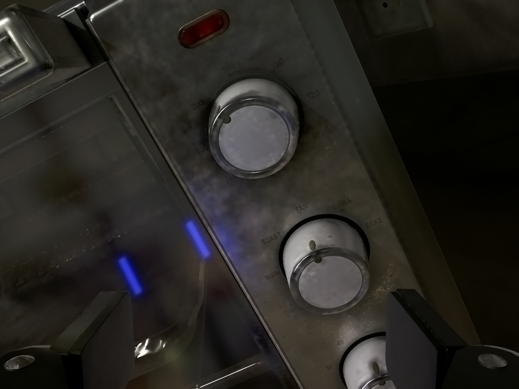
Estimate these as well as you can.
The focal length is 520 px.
Where does the surface at (472, 328) lie vertically with respect to the gripper's line of approach, according to the wrist camera? Measure in inches.
Answer: 2.1in down.
Checking alignment with the surface at (336, 316): does the arm go left or right?
Answer: Right.
Are my fingertips within 9.1in of the surface at (404, 278)? Return a boolean.
Answer: True
How far must the jaws travel forward to reach the level of the surface at (472, 328)? Measure in inches.
Answer: 4.6in.
Along the approach direction, how far must the gripper still advance to reach the surface at (336, 316)? Measure in inches.
Answer: 3.6in.
How far should the hand move laterally to line up with the surface at (472, 328)? Measure in inches.
Answer: 4.3in to the right.
